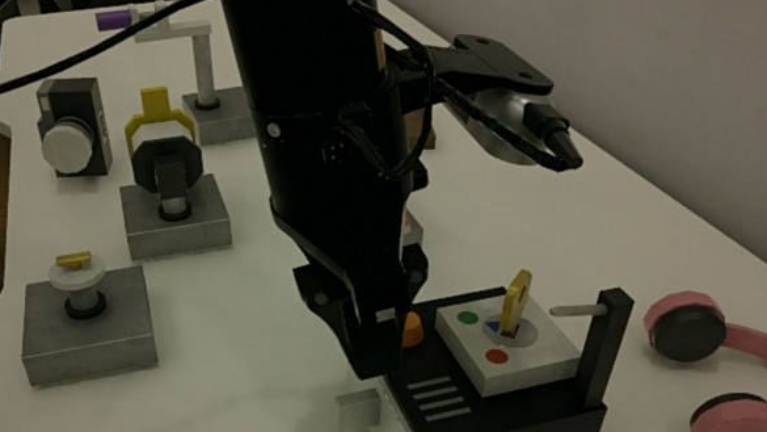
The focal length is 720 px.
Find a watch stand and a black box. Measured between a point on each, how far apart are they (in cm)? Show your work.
Watch stand: at (154, 219), depth ≈ 58.6 cm
Black box: at (487, 416), depth ≈ 36.7 cm
Gap across the image ≈ 24.4 cm
Depth gap = 58.6 - 36.7 = 21.9 cm
Straight-line distance = √(gap across the image² + depth gap²) = √(24.4² + 21.9²) = 32.8 cm
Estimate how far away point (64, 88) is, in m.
0.661
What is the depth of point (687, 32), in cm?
64.5
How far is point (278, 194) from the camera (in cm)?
30.2
